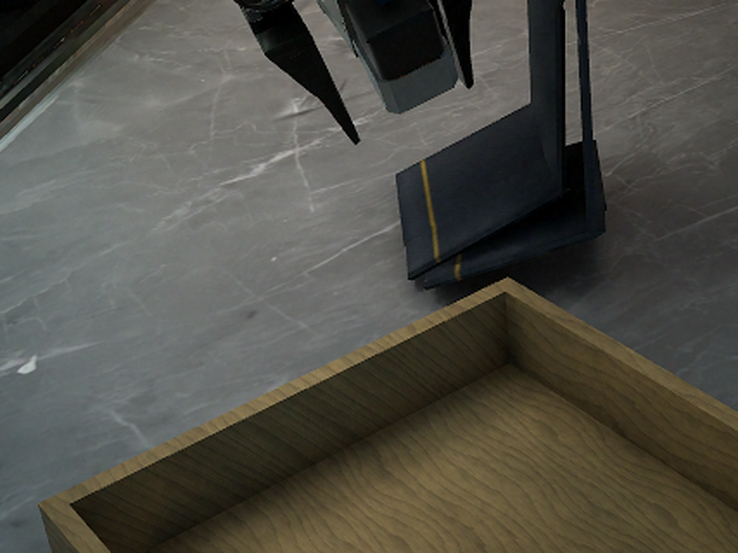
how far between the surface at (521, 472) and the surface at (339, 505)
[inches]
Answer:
About 2.7 inches
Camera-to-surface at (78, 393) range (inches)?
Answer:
About 24.3 inches
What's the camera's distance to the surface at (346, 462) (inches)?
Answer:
About 21.7 inches
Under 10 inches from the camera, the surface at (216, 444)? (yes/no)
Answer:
No
